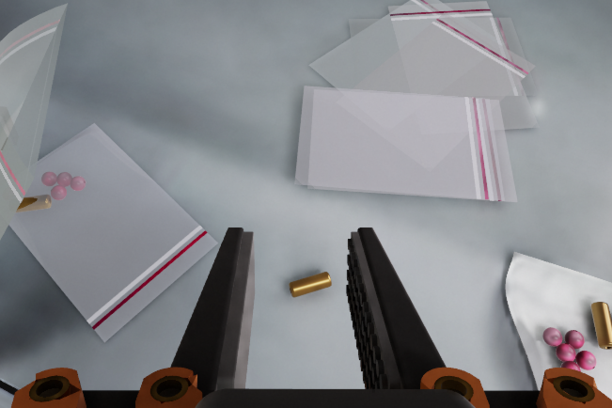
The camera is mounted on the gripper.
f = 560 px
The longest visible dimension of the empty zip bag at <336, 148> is 10.8cm.
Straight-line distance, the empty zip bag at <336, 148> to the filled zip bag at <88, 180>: 13.2cm.
